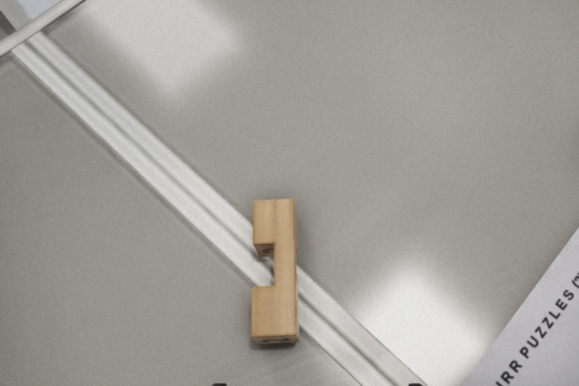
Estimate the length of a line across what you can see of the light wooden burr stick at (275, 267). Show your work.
True size: about 6.3 cm
Opposite edges: (275, 199), (275, 343)
Size in the image = 343 - 199 = 144 px
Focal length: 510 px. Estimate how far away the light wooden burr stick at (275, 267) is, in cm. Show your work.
Distance = focal length * true size / size in the image = 510 * 6.3 / 144 = 22.3 cm
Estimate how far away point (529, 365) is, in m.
0.223
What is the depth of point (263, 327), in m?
0.211
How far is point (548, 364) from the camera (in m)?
0.223
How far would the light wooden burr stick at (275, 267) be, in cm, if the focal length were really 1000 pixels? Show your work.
Distance = focal length * true size / size in the image = 1000 * 6.3 / 144 = 43.8 cm
